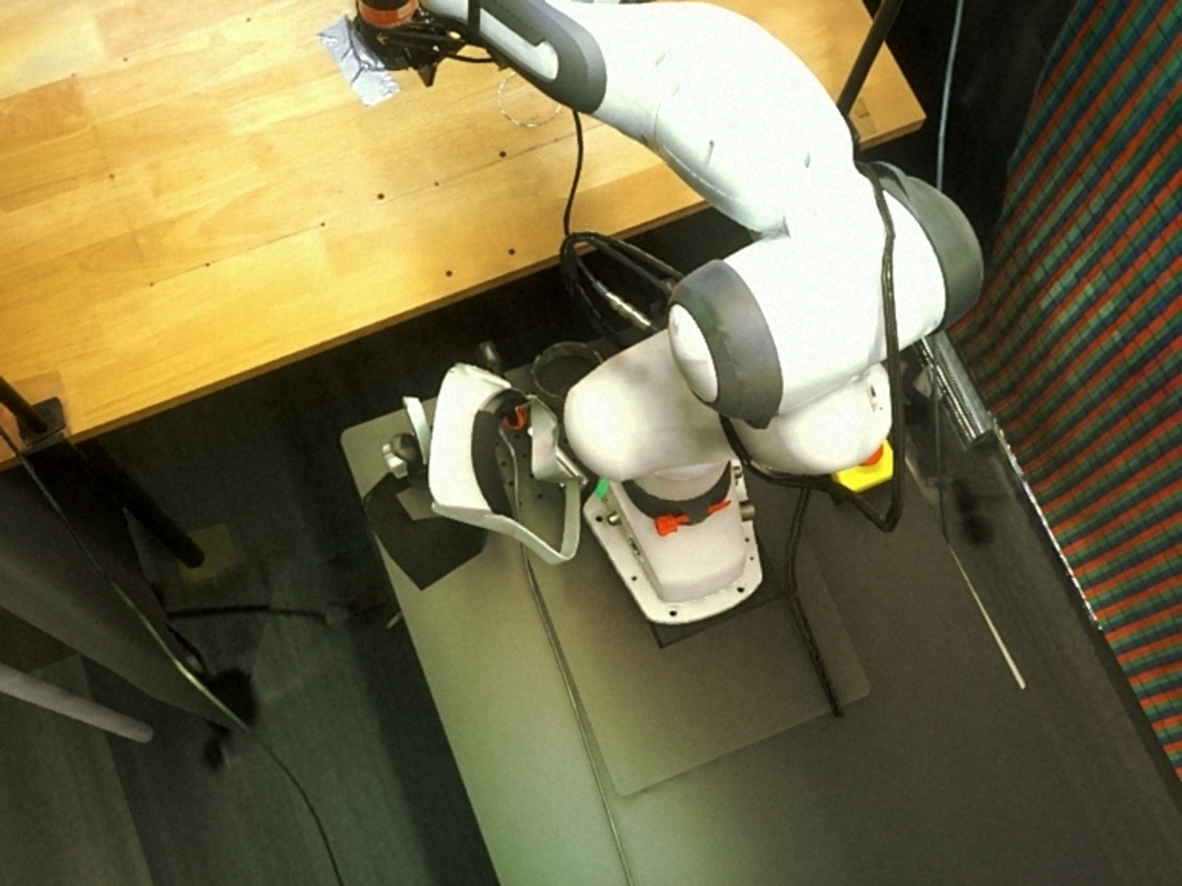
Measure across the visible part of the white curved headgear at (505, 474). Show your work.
Real span ≈ 15.4 cm
Edge pixels: (481, 527), (540, 398)
Span in pixels = √((540 − 481)² + (527 − 398)²) = 142 px
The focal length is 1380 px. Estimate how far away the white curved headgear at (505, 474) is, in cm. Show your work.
Depth = focal length × real span / span in pixels = 1380 × 15.4 / 142 = 149.7 cm
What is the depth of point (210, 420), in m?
2.480
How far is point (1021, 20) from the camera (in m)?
1.587
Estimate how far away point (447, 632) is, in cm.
154.6
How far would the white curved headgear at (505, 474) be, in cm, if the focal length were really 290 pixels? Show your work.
Depth = focal length × real span / span in pixels = 290 × 15.4 / 142 = 31.5 cm
